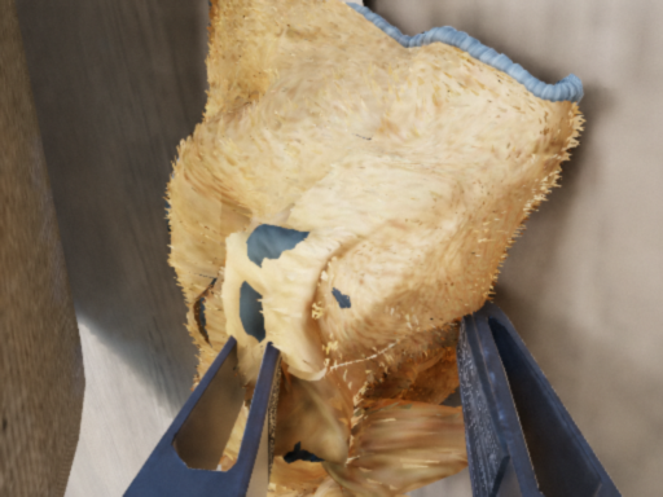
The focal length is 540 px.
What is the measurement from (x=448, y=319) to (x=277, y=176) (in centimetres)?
4.5

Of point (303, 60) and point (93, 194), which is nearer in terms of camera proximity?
point (303, 60)

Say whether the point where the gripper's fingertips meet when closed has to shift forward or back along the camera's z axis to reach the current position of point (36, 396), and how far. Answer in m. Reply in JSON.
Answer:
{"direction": "forward", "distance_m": 0.114}

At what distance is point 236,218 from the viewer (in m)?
0.126

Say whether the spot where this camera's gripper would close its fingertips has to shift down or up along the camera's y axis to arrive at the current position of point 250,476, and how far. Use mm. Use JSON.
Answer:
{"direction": "down", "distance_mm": 20}

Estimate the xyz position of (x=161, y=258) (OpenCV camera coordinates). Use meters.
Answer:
(-0.088, 0.005, 0.277)

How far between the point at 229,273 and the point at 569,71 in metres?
0.075

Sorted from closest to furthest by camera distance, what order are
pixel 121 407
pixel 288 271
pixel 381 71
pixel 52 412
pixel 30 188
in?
pixel 288 271 < pixel 381 71 < pixel 30 188 < pixel 52 412 < pixel 121 407

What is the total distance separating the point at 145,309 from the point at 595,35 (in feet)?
0.935

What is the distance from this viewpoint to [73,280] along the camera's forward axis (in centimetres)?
41.5

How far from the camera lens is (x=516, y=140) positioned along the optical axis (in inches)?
3.78

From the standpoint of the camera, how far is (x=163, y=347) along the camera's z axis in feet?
1.058

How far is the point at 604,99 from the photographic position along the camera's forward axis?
100 millimetres

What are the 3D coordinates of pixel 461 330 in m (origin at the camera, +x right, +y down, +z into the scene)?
(0.028, 0.018, 0.114)

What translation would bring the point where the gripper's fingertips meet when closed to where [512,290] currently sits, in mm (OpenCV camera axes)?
(33, -1, 11)

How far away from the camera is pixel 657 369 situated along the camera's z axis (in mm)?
112

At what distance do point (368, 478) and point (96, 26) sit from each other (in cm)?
22.1

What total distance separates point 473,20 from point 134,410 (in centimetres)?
40.4

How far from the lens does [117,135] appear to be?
0.858 feet

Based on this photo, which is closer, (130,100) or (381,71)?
(381,71)

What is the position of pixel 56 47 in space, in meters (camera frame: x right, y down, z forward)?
(-0.141, -0.104, 0.276)

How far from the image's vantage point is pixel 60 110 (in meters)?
0.305

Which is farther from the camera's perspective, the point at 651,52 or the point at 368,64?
the point at 368,64

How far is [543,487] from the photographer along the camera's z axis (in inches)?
3.67

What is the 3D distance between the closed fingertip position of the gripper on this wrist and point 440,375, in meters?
0.039

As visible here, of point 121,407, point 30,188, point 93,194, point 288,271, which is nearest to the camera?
point 288,271

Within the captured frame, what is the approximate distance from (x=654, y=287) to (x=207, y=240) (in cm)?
9.8
